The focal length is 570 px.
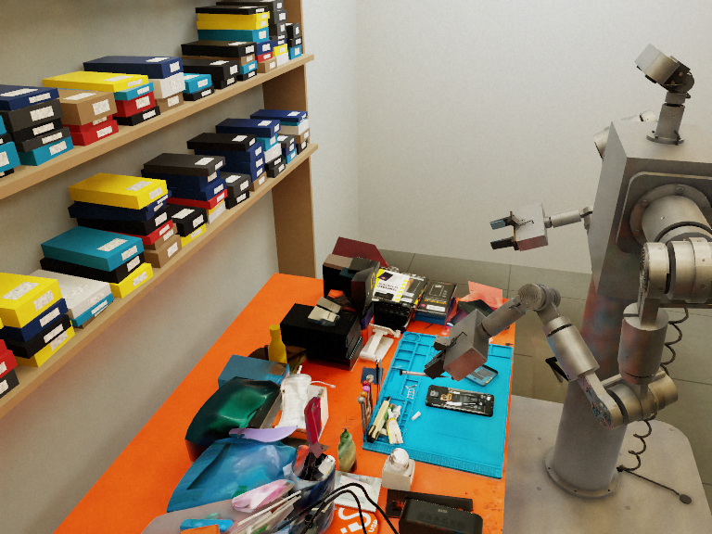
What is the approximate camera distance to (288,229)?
234.6 centimetres

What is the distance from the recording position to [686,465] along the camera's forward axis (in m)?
1.571

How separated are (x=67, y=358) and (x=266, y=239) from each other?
1.325 m

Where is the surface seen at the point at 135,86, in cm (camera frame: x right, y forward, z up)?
(-44.1, 113.3, 36.1)

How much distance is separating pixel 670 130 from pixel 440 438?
2.593ft

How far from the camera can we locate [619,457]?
5.249 feet

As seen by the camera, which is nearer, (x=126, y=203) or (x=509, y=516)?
(x=126, y=203)

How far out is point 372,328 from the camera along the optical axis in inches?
64.16

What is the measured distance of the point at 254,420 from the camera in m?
1.211

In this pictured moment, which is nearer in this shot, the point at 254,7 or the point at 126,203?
the point at 126,203

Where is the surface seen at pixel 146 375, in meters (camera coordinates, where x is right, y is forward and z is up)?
(-0.596, 1.613, -0.311)

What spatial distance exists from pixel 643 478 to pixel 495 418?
1.775 ft

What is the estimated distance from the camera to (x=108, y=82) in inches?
43.24

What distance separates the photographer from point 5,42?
1048 mm

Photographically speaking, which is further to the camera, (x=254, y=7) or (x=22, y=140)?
(x=254, y=7)

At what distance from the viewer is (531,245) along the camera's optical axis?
1657mm

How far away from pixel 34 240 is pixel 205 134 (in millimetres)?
682
